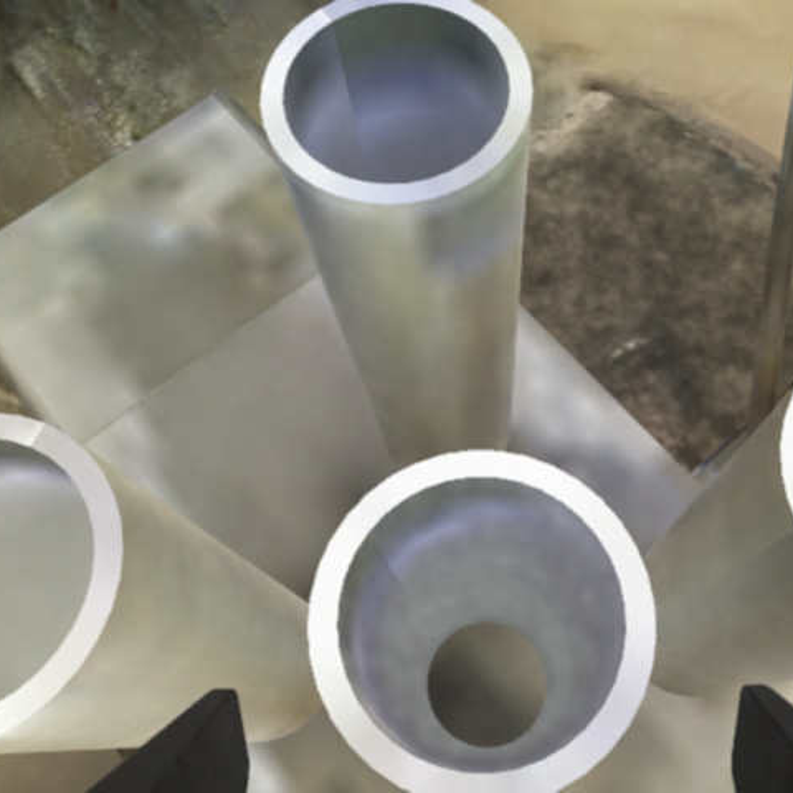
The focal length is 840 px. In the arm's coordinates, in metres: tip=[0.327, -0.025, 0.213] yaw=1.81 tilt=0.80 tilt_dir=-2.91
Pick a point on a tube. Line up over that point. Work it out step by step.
Tube: at (367, 605)
Where the gripper would land: (489, 728)
Gap right in the picture ~ -0.018 m
Gap up in the picture ~ 0.018 m
Picture right, in the arm's axes = (cos(yaw), sin(yaw)) = (cos(1.81), sin(1.81)) = (-0.237, 0.972)
Picture up, in the arm's axes = (-sin(yaw), cos(yaw)) = (-0.972, -0.237)
Move = gap right * picture right + gap up * picture up = -0.018 * (-0.237, 0.972) + 0.018 * (-0.972, -0.237) = (-0.013, -0.022) m
New position = tip + move = (0.327, -0.025) + (-0.013, -0.022) = (0.314, -0.047) m
Distance to move = sqrt((-0.013)**2 + (-0.022)**2) = 0.026 m
Lined up before the move (within 0.02 m)? 0.026 >= 0.02, so no
